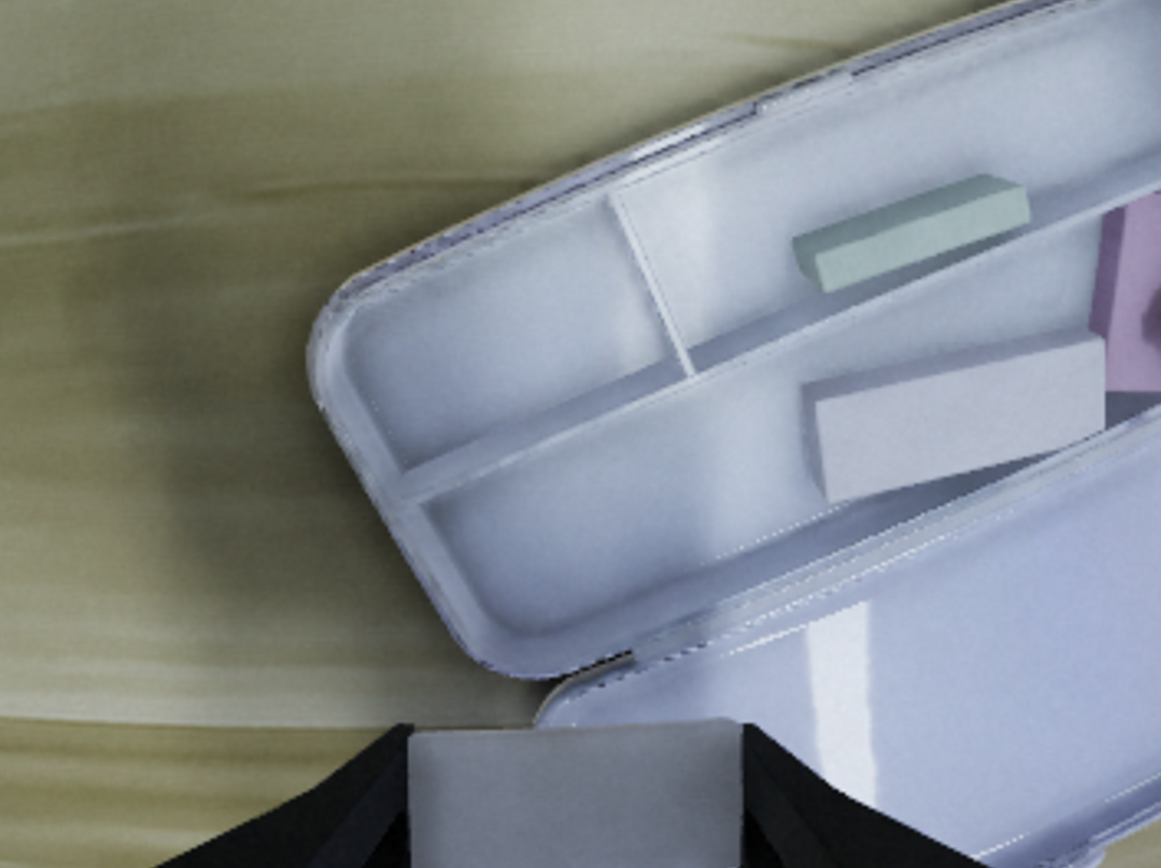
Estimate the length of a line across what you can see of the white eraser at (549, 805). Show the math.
True span ≈ 5.0 cm
Opposite edges: (408, 812), (742, 796)
Span in the image = √((742 − 408)² + (812 − 796)²) = 334 px
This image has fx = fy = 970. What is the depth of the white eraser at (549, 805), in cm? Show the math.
Distance = focal length × true span / span in the image = 970 × 5.0 / 334 = 14.5 cm
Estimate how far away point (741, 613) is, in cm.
19.6
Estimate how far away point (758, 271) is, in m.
0.178
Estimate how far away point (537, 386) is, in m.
0.186
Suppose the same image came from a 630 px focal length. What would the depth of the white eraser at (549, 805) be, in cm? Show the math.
Distance = focal length × true span / span in the image = 630 × 5.0 / 334 = 9.4 cm
